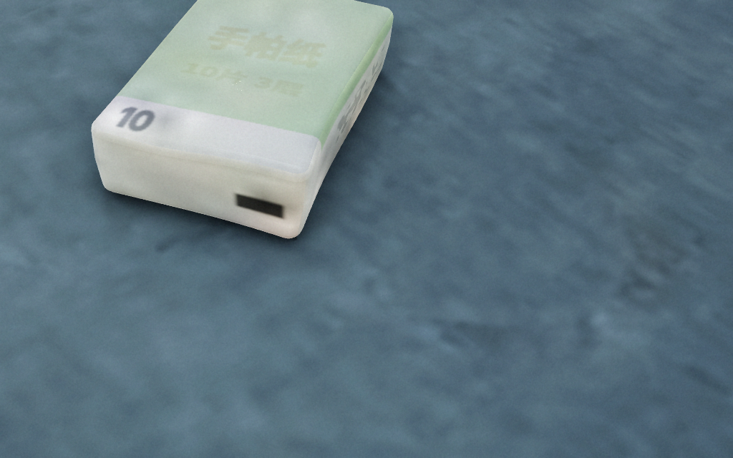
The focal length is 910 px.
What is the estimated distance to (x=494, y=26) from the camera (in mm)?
280

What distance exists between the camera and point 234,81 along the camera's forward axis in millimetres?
223

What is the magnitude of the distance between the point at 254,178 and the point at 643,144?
108 millimetres

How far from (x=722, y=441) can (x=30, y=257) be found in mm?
157

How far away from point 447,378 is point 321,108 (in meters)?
0.07

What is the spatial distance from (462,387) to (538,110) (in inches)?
3.73

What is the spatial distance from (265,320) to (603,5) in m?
0.16

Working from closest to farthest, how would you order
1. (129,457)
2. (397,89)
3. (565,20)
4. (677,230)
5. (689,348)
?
(129,457) → (689,348) → (677,230) → (397,89) → (565,20)

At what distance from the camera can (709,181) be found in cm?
23.7

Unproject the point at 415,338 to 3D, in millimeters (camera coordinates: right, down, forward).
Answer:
(11, 24, 200)

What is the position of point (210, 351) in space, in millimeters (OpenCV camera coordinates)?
(-34, 26, 196)

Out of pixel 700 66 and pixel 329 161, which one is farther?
pixel 700 66

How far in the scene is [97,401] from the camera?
7.35 inches

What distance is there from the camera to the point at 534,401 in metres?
0.19

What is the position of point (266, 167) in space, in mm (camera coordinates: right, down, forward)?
(-22, -14, 204)

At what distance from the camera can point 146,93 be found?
8.64 inches

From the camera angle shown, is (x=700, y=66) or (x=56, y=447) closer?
(x=56, y=447)

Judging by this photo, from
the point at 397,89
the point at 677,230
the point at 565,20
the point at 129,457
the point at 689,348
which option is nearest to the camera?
the point at 129,457

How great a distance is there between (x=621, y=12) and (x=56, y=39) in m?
0.17

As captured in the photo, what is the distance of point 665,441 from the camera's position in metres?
0.18

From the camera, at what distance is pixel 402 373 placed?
194 mm

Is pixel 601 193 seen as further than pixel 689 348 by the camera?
Yes

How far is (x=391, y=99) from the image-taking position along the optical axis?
10.03 inches
